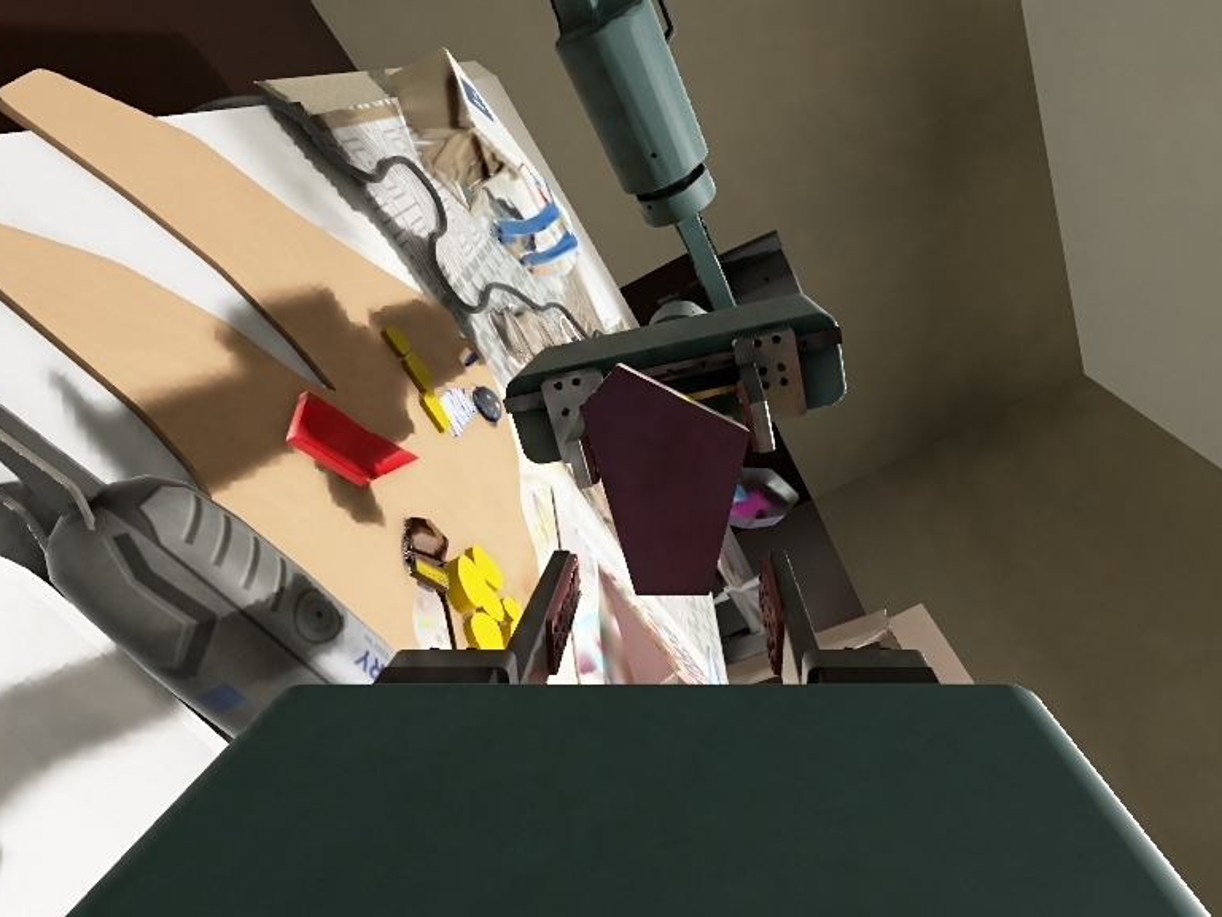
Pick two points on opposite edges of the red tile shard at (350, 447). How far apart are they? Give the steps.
Physical size ≈ 5.3 cm
Edges: (294, 413), (389, 472)
Apparent size = √((389 − 294)² + (472 − 413)²) = 112 px
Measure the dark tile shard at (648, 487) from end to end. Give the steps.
Physical size ≈ 6.7 cm
Edges: (628, 569), (673, 390)
Apparent size = √((673 − 628)² + (569 − 390)²) = 185 px
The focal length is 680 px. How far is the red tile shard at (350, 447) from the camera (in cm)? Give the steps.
Distance = focal length × physical size / apparent size = 680 × 5.3 / 112 = 32.2 cm
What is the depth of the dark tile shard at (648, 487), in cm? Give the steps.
Distance = focal length × physical size / apparent size = 680 × 6.7 / 185 = 24.6 cm
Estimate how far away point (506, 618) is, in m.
0.385
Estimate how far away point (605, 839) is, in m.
0.096
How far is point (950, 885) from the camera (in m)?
0.089
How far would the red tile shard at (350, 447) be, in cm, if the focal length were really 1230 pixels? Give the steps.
Distance = focal length × physical size / apparent size = 1230 × 5.3 / 112 = 58.2 cm
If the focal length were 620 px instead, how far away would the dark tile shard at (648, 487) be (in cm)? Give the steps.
Distance = focal length × physical size / apparent size = 620 × 6.7 / 185 = 22.5 cm
